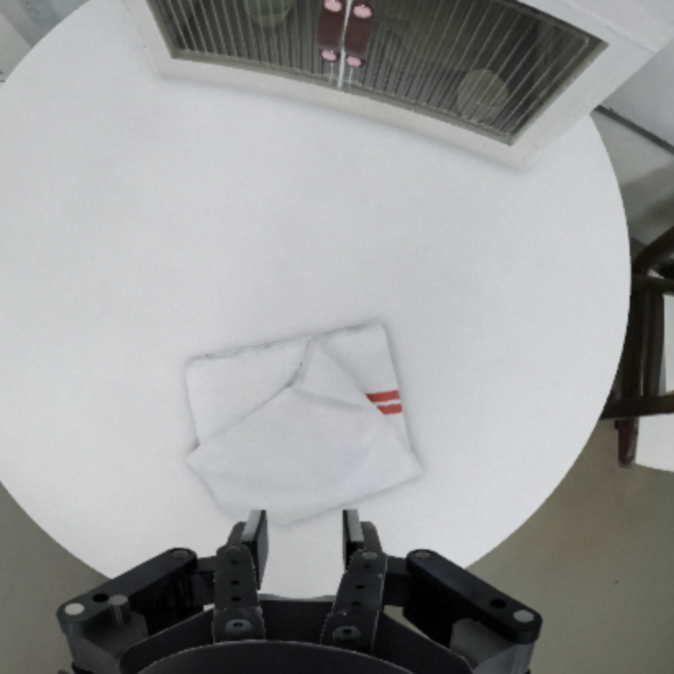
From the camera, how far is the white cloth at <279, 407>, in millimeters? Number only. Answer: 486
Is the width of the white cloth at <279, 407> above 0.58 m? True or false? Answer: false
